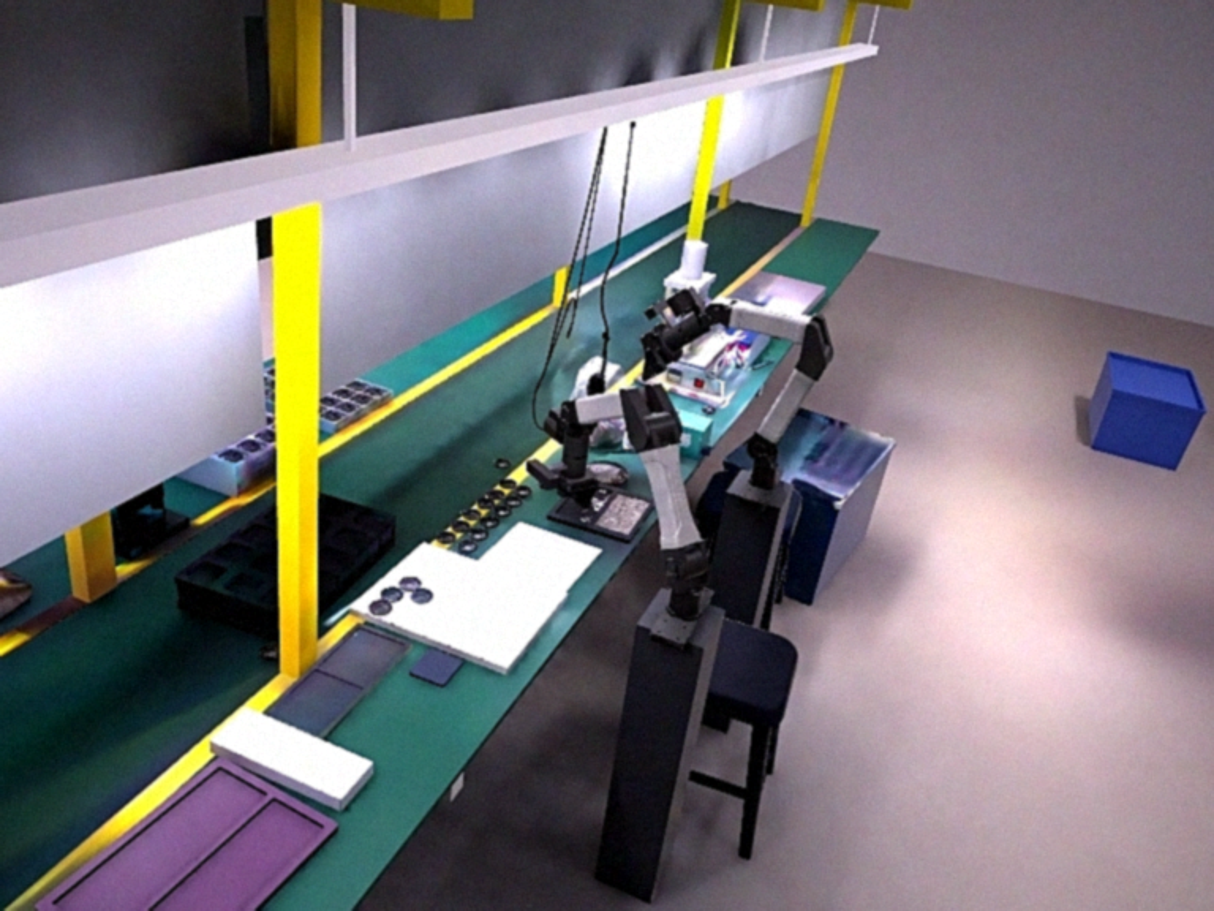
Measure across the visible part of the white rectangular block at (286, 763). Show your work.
Actual span: about 8.5 cm
Edges: (279, 782), (301, 731)
Span in pixels = sqrt((301 - 279)^2 + (782 - 731)^2) = 56 px
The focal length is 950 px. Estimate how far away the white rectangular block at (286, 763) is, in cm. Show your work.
Distance = focal length * actual span / span in pixels = 950 * 8.5 / 56 = 144.2 cm
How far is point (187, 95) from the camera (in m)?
1.106
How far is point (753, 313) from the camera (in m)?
2.208
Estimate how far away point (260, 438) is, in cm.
217.3
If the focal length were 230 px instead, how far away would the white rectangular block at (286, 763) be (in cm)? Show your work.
Distance = focal length * actual span / span in pixels = 230 * 8.5 / 56 = 34.9 cm
